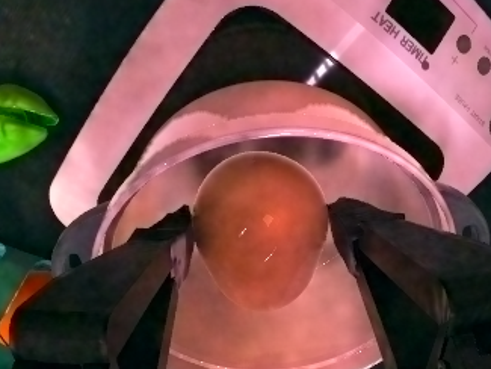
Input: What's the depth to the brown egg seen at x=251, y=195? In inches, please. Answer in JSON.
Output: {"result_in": 4.9}
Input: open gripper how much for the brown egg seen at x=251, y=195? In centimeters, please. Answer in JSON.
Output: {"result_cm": 4.2}
